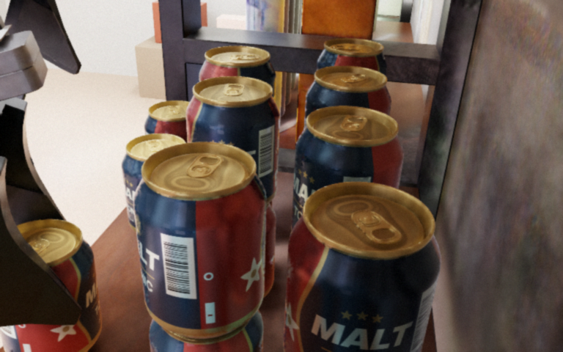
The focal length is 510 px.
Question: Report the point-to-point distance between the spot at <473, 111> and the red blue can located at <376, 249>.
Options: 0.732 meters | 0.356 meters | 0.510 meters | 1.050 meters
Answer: 0.356 meters

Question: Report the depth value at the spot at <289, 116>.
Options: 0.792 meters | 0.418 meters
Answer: 0.792 meters

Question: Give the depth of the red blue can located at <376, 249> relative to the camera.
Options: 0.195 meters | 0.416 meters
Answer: 0.195 meters

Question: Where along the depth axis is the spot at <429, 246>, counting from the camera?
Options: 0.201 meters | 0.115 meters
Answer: 0.201 meters

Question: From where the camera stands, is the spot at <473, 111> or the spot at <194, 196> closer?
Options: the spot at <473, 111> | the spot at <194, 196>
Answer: the spot at <194, 196>

